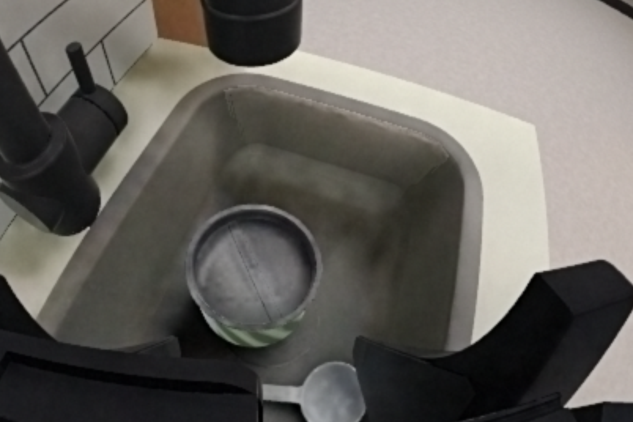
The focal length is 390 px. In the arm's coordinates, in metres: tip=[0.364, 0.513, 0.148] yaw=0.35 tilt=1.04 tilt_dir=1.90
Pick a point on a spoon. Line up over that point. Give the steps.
Spoon: pixel (337, 383)
Going straight down, the gripper lands at: (263, 363)
Gap right in the picture ≈ 0.041 m
Gap up in the picture ≈ -0.013 m
Picture right, in the arm's axes = (cos(yaw), sin(yaw)) = (cos(0.35), sin(0.35)) = (0.939, 0.343)
Picture up, in the arm's axes = (-sin(yaw), cos(yaw)) = (-0.343, 0.939)
Move = gap right × picture right + gap up × picture up = 0.041 × (0.939, 0.343) + (-0.013) × (-0.343, 0.939) = (0.043, 0.002) m
Target = tip + move = (0.364, 0.513) + (0.043, 0.002) = (0.407, 0.515) m
Distance to move = √(0.043² + 0.002²) = 0.043 m
Lined up before the move (within 0.02 m)? 0.043 ≥ 0.02, so no
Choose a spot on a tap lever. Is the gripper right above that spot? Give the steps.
Tap lever: pixel (103, 98)
Going straight down, the gripper lands at: (263, 363)
Gap right in the picture ≈ -0.077 m
Gap up in the picture ≈ 0.098 m
Picture right, in the arm's axes = (cos(yaw), sin(yaw)) = (cos(0.35), sin(0.35)) = (0.939, 0.343)
Picture up, in the arm's axes = (-sin(yaw), cos(yaw)) = (-0.343, 0.939)
Move = gap right × picture right + gap up × picture up = -0.077 × (0.939, 0.343) + 0.098 × (-0.343, 0.939) = (-0.106, 0.066) m
Target = tip + move = (0.364, 0.513) + (-0.106, 0.066) = (0.258, 0.579) m
Distance to move = √((-0.106)² + 0.066²) = 0.125 m
Lined up (within 0.02 m)? 0.125 ≥ 0.02, so no
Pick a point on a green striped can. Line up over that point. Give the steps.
Green striped can: pixel (238, 293)
Going straight down, the gripper lands at: (263, 363)
Gap right in the picture ≈ -0.013 m
Gap up in the picture ≈ 0.029 m
Picture right, in the arm's axes = (cos(yaw), sin(yaw)) = (cos(0.35), sin(0.35)) = (0.939, 0.343)
Picture up, in the arm's axes = (-sin(yaw), cos(yaw)) = (-0.343, 0.939)
Move = gap right × picture right + gap up × picture up = -0.013 × (0.939, 0.343) + 0.029 × (-0.343, 0.939) = (-0.022, 0.023) m
Target = tip + move = (0.364, 0.513) + (-0.022, 0.023) = (0.342, 0.536) m
Distance to move = √((-0.022)² + 0.023²) = 0.032 m
Lined up before the move (within 0.02 m)? 0.032 ≥ 0.02, so no
